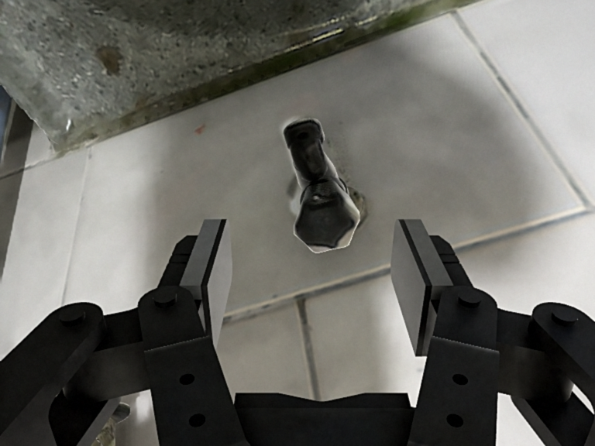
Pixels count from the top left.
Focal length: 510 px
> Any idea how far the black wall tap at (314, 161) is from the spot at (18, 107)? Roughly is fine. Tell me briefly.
Around 42cm.
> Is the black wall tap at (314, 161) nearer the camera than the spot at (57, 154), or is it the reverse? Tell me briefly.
the black wall tap at (314, 161)
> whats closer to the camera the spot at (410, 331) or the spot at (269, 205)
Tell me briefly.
It's the spot at (410, 331).
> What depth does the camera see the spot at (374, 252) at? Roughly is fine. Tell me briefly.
Approximately 29cm.
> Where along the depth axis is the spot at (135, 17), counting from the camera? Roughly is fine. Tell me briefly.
Close to 41cm.
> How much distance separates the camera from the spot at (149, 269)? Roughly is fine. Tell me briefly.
It's about 33cm away.
